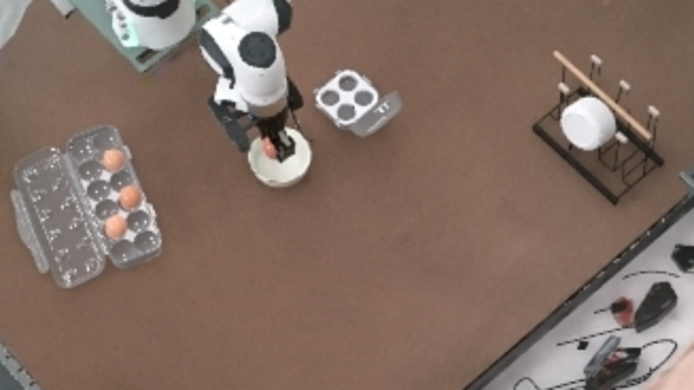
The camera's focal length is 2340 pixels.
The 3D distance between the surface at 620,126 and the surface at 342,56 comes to 1.8 ft.
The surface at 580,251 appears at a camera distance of 14.4 ft.
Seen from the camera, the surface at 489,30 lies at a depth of 15.2 ft.
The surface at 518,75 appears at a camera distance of 15.0 ft.
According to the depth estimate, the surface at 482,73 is 15.0 ft from the camera.
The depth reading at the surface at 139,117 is 15.0 ft.
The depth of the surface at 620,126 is 14.7 ft.
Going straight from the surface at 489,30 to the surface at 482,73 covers 0.3 ft.
